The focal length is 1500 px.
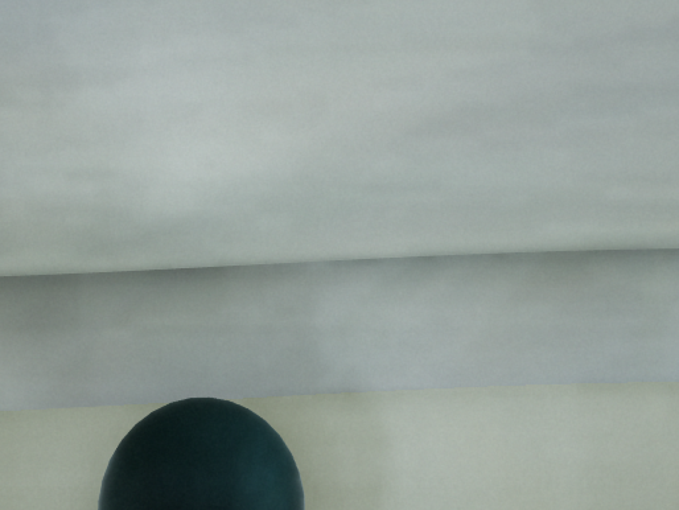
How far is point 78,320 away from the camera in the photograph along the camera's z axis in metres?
0.114

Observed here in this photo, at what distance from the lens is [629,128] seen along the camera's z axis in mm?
75

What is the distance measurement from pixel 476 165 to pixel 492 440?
0.041 meters

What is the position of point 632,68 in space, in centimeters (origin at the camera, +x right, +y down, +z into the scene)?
(1.2, -0.8, 6.3)

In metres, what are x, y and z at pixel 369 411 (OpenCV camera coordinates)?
(0.002, 0.012, 0.117)

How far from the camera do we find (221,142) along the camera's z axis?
0.072 meters

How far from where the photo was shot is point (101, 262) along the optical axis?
0.108 metres

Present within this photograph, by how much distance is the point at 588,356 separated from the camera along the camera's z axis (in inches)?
4.63

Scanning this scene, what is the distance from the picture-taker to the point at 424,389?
4.63 inches

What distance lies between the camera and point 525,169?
0.083m

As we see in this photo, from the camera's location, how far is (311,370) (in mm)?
116

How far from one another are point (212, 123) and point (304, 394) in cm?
5.2

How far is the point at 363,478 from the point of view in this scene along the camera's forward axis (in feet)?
0.382

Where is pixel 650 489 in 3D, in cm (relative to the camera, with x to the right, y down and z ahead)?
(2.4, 1.8, 11.7)
